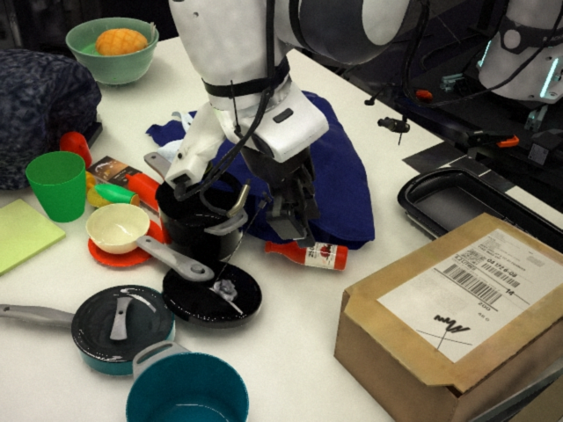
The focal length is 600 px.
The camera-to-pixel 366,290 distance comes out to 62.5 cm.
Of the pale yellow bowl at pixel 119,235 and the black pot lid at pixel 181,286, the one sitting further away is the pale yellow bowl.
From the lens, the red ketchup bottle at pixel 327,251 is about 78.3 cm away.
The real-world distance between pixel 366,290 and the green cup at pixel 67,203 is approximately 43.6 cm.
